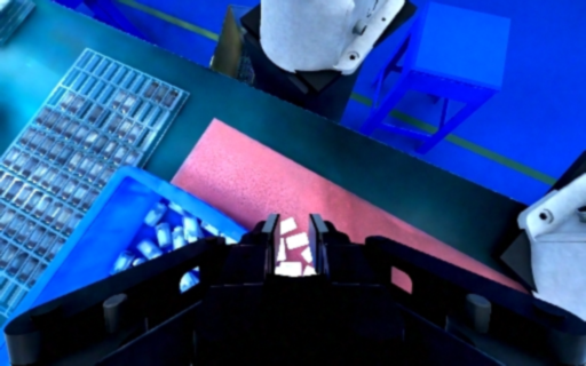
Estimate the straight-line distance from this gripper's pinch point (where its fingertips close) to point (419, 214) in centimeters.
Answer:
19.8

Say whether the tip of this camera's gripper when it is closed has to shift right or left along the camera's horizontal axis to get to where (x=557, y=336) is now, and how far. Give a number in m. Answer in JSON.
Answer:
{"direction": "right", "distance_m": 0.055}

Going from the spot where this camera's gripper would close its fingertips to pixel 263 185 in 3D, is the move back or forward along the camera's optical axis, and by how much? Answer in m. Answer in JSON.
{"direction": "forward", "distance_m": 0.134}

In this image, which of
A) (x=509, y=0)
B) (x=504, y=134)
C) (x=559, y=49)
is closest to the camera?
(x=504, y=134)

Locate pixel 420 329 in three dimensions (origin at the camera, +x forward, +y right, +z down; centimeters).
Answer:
(4.6, 2.8, 3.2)

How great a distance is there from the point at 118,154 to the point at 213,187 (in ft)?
0.430

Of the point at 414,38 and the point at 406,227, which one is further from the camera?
the point at 414,38

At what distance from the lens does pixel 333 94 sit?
1.242 ft

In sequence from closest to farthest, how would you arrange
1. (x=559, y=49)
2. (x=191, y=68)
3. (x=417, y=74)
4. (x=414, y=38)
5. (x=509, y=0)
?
(x=191, y=68)
(x=417, y=74)
(x=414, y=38)
(x=559, y=49)
(x=509, y=0)

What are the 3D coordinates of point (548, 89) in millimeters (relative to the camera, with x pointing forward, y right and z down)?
(1098, 1343, -490)

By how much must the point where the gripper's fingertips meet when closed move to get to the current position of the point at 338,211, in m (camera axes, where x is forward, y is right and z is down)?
(0.124, 0.055, 0.003)

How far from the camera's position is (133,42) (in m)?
0.323

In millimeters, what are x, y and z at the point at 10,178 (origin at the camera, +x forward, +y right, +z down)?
(271, -366, -5)

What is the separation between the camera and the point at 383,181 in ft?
0.878

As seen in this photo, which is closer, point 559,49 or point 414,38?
point 414,38

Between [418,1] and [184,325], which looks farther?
[418,1]

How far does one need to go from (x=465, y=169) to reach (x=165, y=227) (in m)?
1.268

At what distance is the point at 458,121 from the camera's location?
785 millimetres

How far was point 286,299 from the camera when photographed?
5.5 centimetres

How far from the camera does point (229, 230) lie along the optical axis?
0.624 feet

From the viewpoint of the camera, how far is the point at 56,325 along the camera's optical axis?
1.82 inches

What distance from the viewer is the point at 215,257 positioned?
0.086 metres

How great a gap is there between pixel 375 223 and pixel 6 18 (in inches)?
24.56

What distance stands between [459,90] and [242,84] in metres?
0.723

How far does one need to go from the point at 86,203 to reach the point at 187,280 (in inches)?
6.62

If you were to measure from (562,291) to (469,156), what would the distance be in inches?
41.71

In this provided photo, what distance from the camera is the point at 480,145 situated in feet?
3.437
